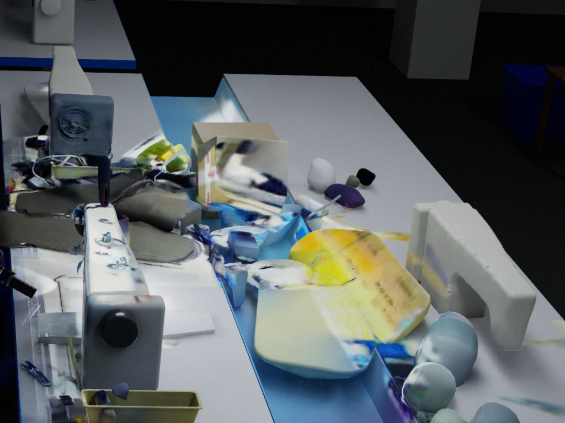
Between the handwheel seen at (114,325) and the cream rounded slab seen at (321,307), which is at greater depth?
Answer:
the cream rounded slab
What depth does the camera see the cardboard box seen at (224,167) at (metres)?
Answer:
3.93 metres
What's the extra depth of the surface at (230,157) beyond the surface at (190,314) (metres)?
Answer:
0.57 metres
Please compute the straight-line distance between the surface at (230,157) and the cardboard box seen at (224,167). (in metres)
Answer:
0.04 metres
